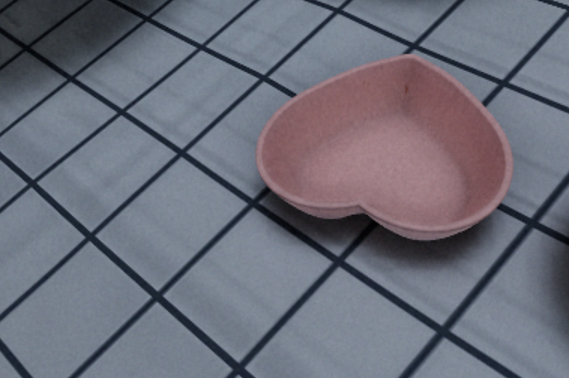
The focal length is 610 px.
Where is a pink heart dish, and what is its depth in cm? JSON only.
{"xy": [325, 137], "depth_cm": 21.5}
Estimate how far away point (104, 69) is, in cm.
27.1
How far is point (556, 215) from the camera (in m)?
0.188
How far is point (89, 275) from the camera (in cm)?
21.2
